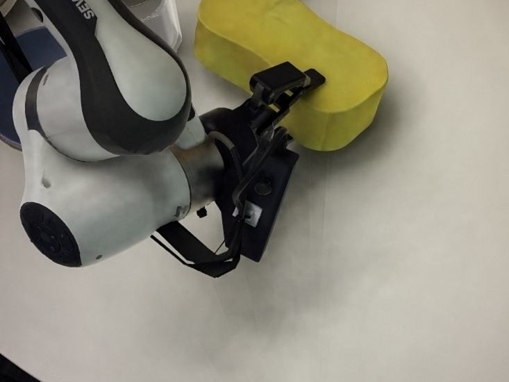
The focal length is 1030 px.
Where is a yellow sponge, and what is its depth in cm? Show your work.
Pixel: (269, 27)
Opposite edges: (201, 0), (372, 122)
Apparent size = √((372 - 201)² + (122 - 0)²) = 210 px
Physical size ≈ 23.2 cm
Depth = focal length × physical size / apparent size = 1030 × 23.2 / 210 = 113.8 cm
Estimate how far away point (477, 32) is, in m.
1.23
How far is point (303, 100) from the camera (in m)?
1.08
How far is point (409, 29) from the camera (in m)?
1.24
